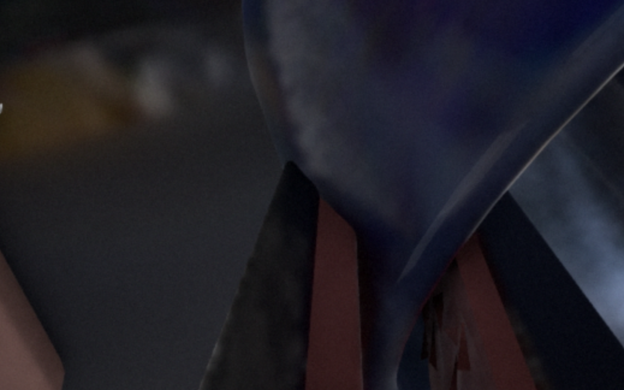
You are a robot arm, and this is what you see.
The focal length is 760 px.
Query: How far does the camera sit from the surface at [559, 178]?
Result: 11.7 centimetres
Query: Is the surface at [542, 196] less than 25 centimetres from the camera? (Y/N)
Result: Y
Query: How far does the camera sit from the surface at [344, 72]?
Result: 6.0 centimetres
